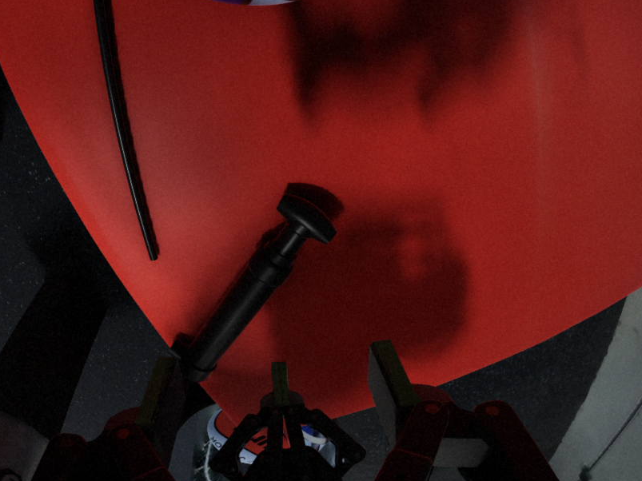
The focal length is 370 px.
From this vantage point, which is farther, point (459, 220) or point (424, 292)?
point (424, 292)

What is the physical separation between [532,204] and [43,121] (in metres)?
0.446

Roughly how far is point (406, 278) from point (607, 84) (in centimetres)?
29.4

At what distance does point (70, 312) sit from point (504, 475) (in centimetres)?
86.1

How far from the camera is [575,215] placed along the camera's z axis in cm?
35.1

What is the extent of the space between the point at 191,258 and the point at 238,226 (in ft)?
0.173

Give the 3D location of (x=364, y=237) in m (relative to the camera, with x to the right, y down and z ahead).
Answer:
(0.038, -0.002, 0.324)

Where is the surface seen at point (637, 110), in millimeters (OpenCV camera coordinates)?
(357, -144, 294)

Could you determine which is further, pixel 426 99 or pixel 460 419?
pixel 426 99

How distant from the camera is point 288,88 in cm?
24.9

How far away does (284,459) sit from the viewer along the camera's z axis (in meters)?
0.258

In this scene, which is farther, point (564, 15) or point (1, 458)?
point (1, 458)

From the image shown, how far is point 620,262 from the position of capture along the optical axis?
410mm

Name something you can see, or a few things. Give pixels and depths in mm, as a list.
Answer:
- long thin black rod [117,117]: 228 mm
- black hand pump [242,303]: 299 mm

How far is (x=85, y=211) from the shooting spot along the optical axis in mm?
268

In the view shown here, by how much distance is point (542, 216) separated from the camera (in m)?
0.344

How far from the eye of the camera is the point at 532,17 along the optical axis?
0.783ft

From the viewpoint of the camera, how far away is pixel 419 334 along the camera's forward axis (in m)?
0.402
